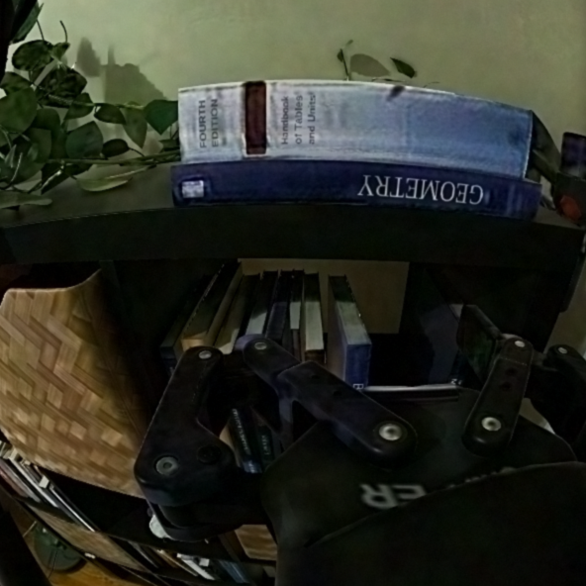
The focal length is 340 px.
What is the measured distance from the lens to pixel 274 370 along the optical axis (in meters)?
0.100

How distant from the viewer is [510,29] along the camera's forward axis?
40.3cm

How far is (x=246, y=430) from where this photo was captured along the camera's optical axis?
0.366 metres

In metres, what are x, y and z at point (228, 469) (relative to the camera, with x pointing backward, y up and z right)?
(-0.067, -0.038, -0.015)

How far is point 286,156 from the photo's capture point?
0.201 meters

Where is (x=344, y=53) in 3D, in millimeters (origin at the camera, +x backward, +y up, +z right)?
(-477, 407, 78)

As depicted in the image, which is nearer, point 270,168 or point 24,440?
point 270,168

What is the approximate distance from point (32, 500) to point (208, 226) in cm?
99.7

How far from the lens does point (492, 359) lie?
0.390 ft

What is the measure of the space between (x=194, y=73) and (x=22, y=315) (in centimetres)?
49.1

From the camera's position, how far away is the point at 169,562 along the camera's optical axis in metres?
0.762

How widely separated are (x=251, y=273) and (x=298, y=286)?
287mm

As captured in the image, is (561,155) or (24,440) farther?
(561,155)

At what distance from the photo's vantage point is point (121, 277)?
0.835ft

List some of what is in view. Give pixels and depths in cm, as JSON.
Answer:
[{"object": "thick white book", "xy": [474, 137], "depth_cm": 18.1}, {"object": "purple cylinder", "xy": [575, 162], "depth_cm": 36.7}, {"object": "blue geometry book", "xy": [391, 186], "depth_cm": 20.2}]

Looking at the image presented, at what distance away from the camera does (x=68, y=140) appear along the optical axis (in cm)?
35.1

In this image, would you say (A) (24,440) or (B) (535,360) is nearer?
(B) (535,360)

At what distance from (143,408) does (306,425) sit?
0.932 ft
